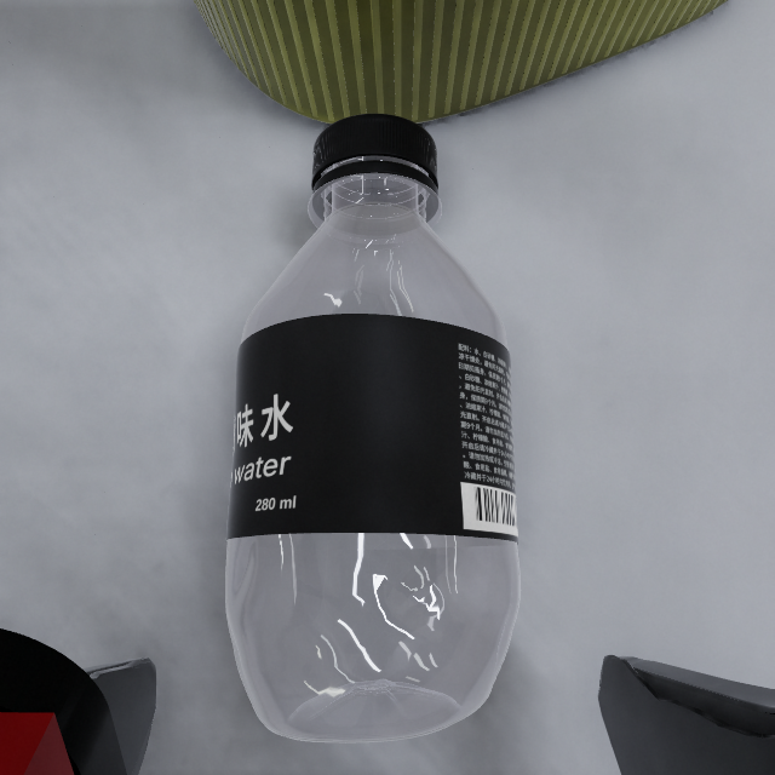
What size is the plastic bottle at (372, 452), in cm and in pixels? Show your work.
Physical span: about 12.1 cm
Opposite edges: (372, 156), (372, 742)
Apparent span = 742 - 156 = 586 px
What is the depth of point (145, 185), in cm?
21.4
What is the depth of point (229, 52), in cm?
21.5
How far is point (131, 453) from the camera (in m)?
0.192
